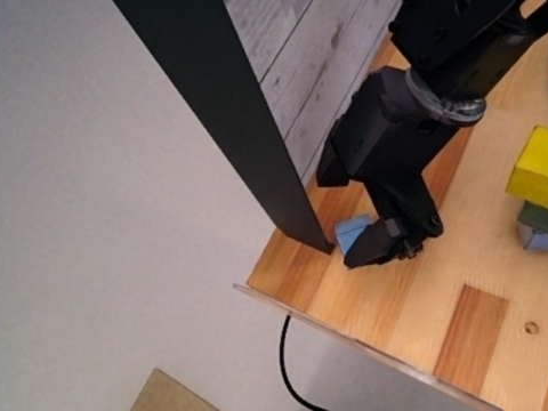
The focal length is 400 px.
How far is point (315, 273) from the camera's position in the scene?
0.989 ft

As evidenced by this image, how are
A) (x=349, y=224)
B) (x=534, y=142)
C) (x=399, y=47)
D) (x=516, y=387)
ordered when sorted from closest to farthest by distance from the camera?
(x=399, y=47) → (x=534, y=142) → (x=516, y=387) → (x=349, y=224)

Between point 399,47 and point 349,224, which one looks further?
point 349,224

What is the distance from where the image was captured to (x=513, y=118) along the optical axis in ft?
1.010

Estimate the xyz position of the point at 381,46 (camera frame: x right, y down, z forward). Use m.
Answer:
(0.107, -0.155, 0.385)

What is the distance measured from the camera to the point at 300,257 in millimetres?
311

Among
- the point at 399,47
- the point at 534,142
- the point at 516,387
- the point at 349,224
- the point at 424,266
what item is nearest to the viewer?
the point at 399,47

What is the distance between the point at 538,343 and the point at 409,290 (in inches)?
3.14

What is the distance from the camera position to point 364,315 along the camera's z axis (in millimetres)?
276

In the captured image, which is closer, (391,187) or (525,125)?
(391,187)

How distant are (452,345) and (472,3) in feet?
0.656

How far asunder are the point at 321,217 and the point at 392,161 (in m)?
0.135

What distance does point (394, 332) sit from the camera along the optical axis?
265 millimetres

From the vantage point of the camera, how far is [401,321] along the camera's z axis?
0.876 ft

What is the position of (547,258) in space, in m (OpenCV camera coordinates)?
(0.180, 0.035, 0.256)

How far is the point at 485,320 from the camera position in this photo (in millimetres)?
251

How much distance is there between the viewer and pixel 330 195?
0.328 meters

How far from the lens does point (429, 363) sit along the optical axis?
25.0cm

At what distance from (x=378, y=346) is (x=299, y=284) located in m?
0.071

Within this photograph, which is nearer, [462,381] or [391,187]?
[391,187]

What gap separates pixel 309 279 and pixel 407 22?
0.627 feet

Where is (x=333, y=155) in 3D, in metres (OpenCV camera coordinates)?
(0.039, -0.031, 0.248)

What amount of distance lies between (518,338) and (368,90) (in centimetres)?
18.4
